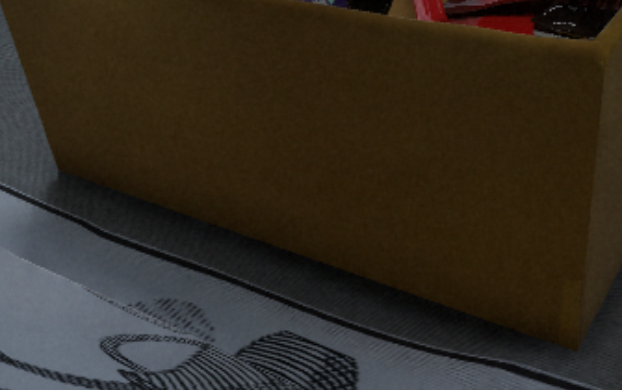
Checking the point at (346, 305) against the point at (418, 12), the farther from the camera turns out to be the point at (418, 12).
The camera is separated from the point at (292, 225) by 35.3 cm.
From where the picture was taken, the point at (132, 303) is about 35.1 cm away.
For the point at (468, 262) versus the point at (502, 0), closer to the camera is the point at (468, 262).
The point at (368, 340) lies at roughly 32.2 cm from the camera.
